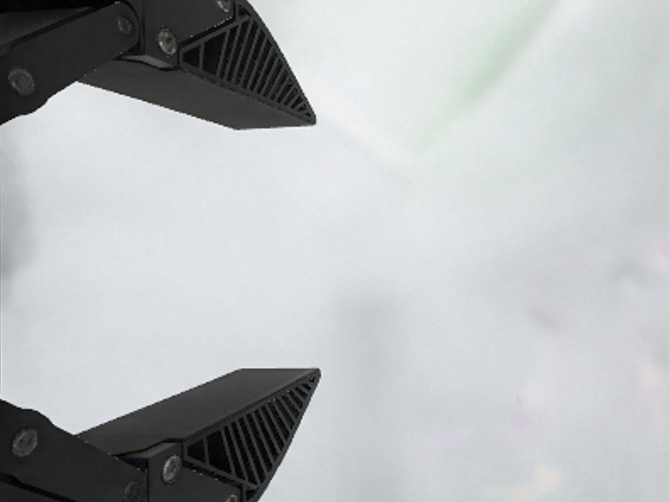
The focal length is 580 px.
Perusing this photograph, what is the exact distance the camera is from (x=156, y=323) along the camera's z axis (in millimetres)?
311

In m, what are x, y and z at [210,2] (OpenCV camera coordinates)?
(-0.025, -0.057, 0.144)

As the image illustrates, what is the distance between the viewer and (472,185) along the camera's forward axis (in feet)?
0.847

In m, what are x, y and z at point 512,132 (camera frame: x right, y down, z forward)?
(0.081, -0.054, 0.251)

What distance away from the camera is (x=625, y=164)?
0.768ft

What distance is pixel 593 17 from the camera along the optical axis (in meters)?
0.236

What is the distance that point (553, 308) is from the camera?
0.249 meters

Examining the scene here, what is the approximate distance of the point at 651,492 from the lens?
23.8 centimetres

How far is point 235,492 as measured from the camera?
0.502 feet

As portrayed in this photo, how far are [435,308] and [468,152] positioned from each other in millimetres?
73

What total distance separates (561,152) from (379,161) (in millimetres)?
83

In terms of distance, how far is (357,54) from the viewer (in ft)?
0.897

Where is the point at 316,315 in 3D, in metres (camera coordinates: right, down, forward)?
(-0.003, 0.028, 0.286)

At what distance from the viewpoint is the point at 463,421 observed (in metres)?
0.265
